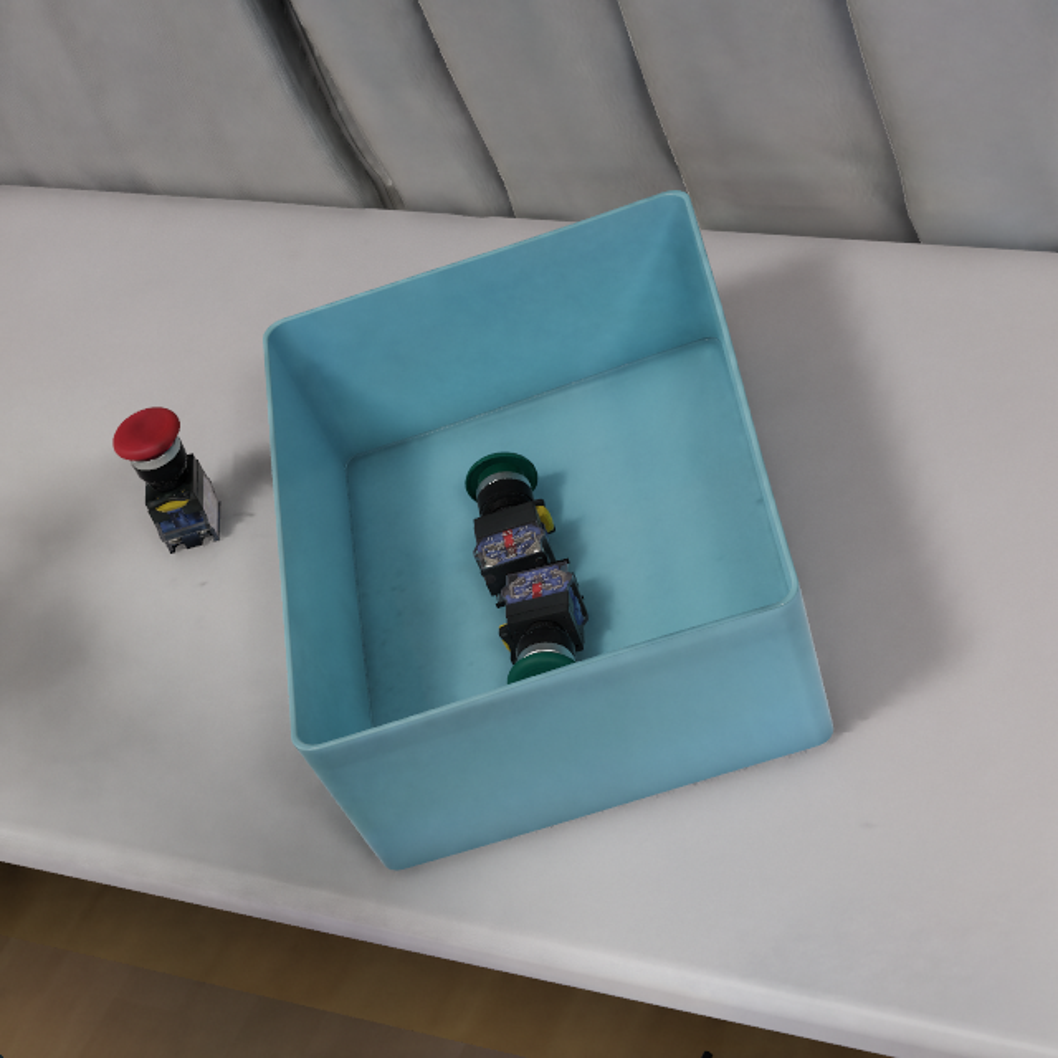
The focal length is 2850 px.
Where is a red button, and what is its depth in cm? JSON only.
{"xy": [187, 488], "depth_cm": 153.2}
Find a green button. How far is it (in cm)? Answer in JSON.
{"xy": [543, 620], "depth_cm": 138.9}
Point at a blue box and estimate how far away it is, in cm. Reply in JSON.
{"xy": [376, 476], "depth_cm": 155.2}
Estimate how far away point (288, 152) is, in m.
1.703
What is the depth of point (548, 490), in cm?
149.9
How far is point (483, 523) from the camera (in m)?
1.448
